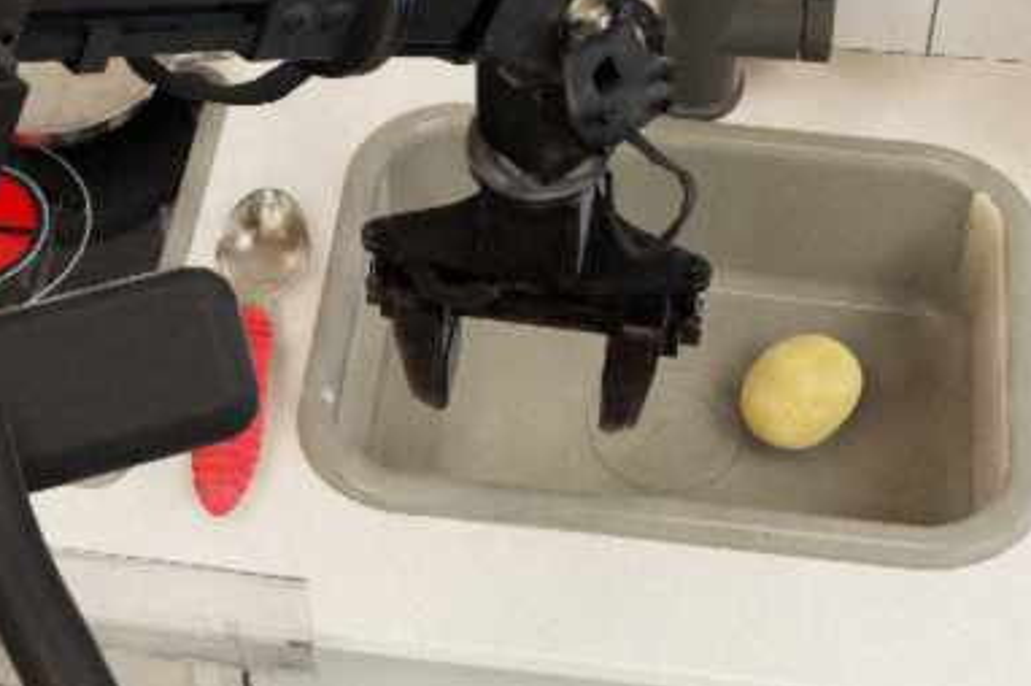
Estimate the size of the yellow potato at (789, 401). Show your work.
Actual span ≈ 4.5 cm
Edge pixels: (757, 434), (844, 347)
Span in pixels = sqrt((844 - 757)^2 + (434 - 347)^2) = 123 px
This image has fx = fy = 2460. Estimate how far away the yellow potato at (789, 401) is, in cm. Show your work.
Distance from the camera = focal length * actual span / span in pixels = 2460 * 4.5 / 123 = 90.0 cm
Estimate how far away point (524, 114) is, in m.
0.662
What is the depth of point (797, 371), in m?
0.862
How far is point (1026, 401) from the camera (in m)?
0.803
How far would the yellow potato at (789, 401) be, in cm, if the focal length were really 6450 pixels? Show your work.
Distance from the camera = focal length * actual span / span in pixels = 6450 * 4.5 / 123 = 236.0 cm
